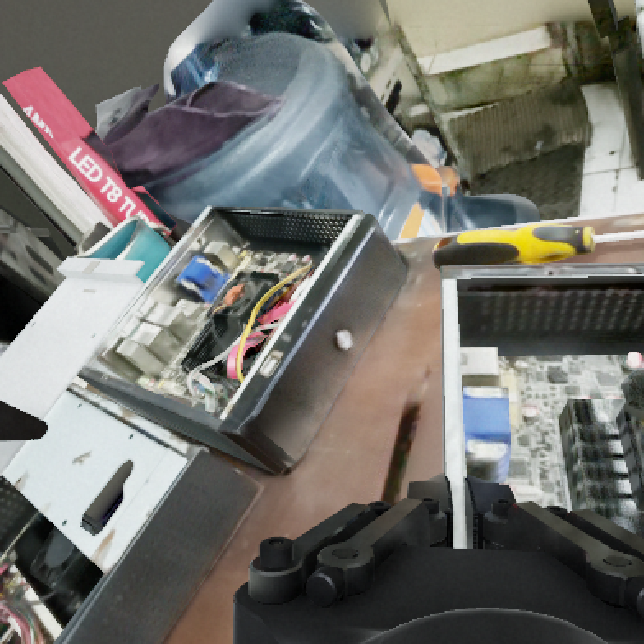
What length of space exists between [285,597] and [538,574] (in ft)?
0.169

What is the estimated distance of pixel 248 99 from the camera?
63.3 cm

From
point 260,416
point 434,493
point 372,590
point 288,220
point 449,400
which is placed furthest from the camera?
point 288,220

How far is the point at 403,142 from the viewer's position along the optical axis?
843mm

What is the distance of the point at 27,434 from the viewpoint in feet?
0.868

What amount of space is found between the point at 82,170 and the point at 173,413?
1.174 ft

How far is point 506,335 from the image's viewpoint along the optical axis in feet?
0.981

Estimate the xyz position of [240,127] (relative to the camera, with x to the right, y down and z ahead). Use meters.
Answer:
(-0.080, -0.196, 0.616)

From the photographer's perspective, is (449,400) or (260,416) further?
(260,416)

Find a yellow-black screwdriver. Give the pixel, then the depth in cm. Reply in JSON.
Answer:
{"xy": [531, 239], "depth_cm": 38.9}

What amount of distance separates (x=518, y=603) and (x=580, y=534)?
2.4 centimetres

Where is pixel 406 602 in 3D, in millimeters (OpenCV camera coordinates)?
(16, 51, 110)

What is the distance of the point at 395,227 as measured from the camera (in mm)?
741

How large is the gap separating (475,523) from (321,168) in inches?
22.26

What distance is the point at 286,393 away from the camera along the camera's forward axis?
15.58 inches

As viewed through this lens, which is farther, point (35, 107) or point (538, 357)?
point (35, 107)

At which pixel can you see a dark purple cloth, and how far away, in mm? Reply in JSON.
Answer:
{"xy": [178, 148], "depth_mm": 655}

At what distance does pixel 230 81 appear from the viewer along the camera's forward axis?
655 millimetres

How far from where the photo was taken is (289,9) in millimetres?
702
